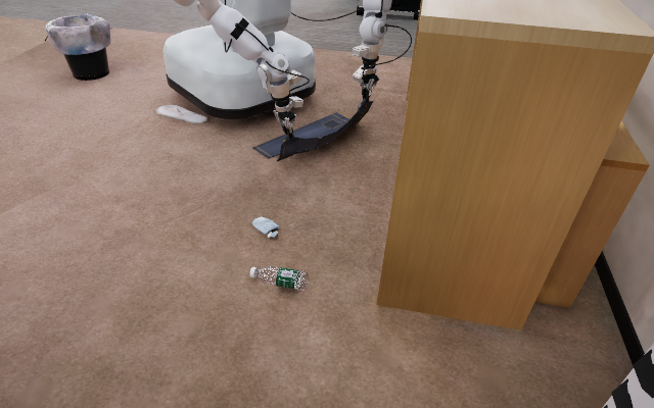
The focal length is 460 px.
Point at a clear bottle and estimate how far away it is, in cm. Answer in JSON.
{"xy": [283, 279], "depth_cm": 129.5}
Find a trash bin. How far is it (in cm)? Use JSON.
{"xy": [76, 31], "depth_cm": 219.1}
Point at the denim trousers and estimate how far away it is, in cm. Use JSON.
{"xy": [312, 132], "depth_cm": 203.3}
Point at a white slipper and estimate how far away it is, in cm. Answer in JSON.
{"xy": [171, 111], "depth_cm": 212.0}
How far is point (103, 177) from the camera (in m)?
1.72
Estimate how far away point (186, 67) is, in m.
1.98
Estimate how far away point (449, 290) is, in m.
1.20
